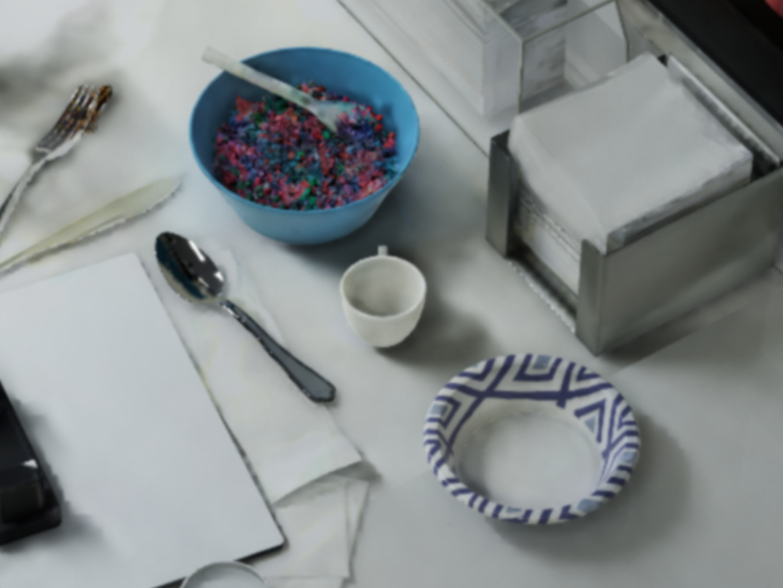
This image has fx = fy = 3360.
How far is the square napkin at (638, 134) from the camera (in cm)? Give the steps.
Actual span ≈ 13.6 cm
Opposite edges: (540, 198), (695, 98)
Span in pixels = √((695 − 540)² + (198 − 98)²) = 184 px
Depth = focal length × actual span ÷ span in pixels = 3360 × 13.6 ÷ 184 = 248.3 cm
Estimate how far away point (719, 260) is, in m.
2.466
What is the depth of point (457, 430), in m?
2.410
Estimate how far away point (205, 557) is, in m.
2.358
